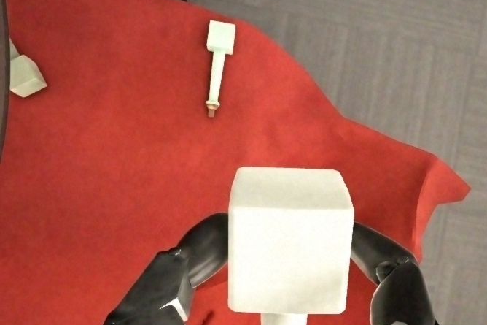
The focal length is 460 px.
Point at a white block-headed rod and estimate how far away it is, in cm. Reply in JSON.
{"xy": [292, 272], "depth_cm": 15.4}
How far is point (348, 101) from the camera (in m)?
1.061
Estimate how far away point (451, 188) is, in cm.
89.4
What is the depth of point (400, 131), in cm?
107.5
